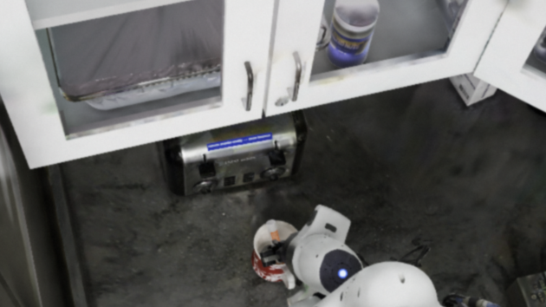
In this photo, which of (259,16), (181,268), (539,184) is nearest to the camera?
(259,16)

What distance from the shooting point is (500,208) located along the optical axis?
191.7cm

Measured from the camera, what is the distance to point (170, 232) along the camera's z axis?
1.85 metres

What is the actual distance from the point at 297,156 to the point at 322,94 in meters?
0.40

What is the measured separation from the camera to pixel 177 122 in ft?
4.55

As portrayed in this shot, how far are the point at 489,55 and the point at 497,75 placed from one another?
0.144 feet

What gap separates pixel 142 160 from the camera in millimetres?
1915

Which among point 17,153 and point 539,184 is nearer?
point 17,153

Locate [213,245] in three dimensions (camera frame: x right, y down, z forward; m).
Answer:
(-0.119, 0.185, 1.840)

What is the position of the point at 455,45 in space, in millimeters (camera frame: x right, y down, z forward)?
(281, -166, 1417)

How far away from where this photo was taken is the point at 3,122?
132.2 cm

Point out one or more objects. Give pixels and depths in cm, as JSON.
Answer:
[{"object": "marker", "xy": [271, 224], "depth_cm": 175.4}]

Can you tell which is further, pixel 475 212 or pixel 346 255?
pixel 475 212

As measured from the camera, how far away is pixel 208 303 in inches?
70.30

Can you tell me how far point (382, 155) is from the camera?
1955mm

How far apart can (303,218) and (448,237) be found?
29.9 cm

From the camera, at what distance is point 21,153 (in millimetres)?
1530

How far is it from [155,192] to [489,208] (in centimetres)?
69.3
